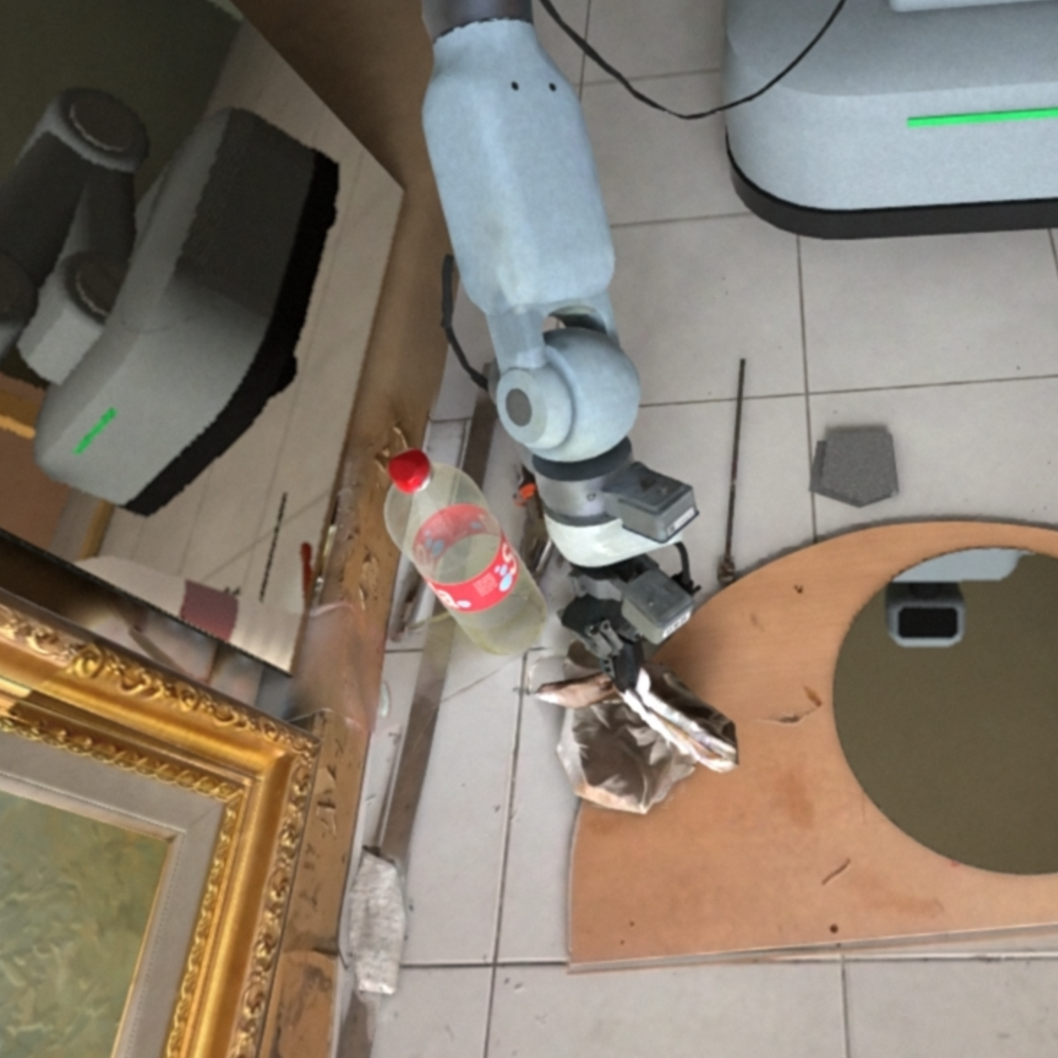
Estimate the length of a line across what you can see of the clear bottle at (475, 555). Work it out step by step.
Actual size: about 8.1 cm
Edges: (429, 584), (507, 537)
Size in pixels = sqrt((507 - 429)^2 + (584 - 537)^2) = 91 px
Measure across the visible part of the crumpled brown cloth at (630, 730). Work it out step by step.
Actual size: about 14.9 cm
Edges: (576, 794), (677, 676)
Size in pixels = sqrt((677 - 576)^2 + (794 - 676)^2) = 155 px
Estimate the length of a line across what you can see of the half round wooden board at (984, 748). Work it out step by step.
Actual size: about 39.7 cm
Edges: (965, 522), (1000, 929)
Size in pixels = sqrt((1000 - 965)^2 + (929 - 522)^2) = 409 px
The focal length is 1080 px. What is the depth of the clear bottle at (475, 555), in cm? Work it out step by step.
Depth = focal length * actual size / size in pixels = 1080 * 8.1 / 91 = 96.1 cm
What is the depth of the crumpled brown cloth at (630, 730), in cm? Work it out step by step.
Depth = focal length * actual size / size in pixels = 1080 * 14.9 / 155 = 103.8 cm
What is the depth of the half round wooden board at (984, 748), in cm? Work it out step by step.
Depth = focal length * actual size / size in pixels = 1080 * 39.7 / 409 = 104.8 cm
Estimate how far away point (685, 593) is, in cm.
83.2
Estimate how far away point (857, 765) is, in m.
1.000
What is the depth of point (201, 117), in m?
1.064
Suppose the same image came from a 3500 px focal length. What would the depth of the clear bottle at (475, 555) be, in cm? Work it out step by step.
Depth = focal length * actual size / size in pixels = 3500 * 8.1 / 91 = 311.5 cm
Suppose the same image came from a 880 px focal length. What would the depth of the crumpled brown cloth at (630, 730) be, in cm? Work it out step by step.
Depth = focal length * actual size / size in pixels = 880 * 14.9 / 155 = 84.6 cm
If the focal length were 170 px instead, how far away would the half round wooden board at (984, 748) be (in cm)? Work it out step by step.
Depth = focal length * actual size / size in pixels = 170 * 39.7 / 409 = 16.5 cm
